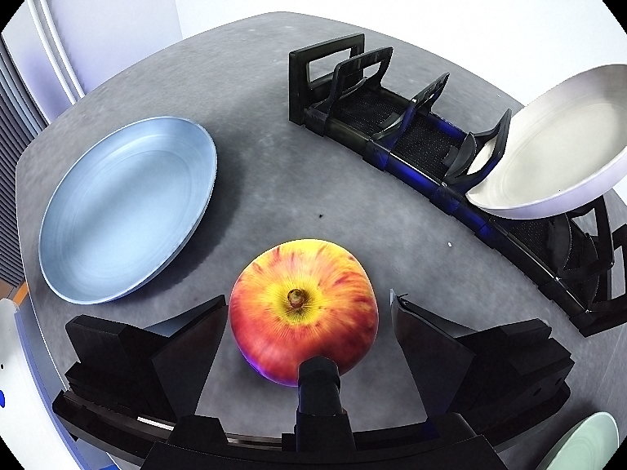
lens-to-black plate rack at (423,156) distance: 0.22 metres
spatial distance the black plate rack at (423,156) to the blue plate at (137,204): 0.26 metres
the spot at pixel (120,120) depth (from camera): 0.26 metres
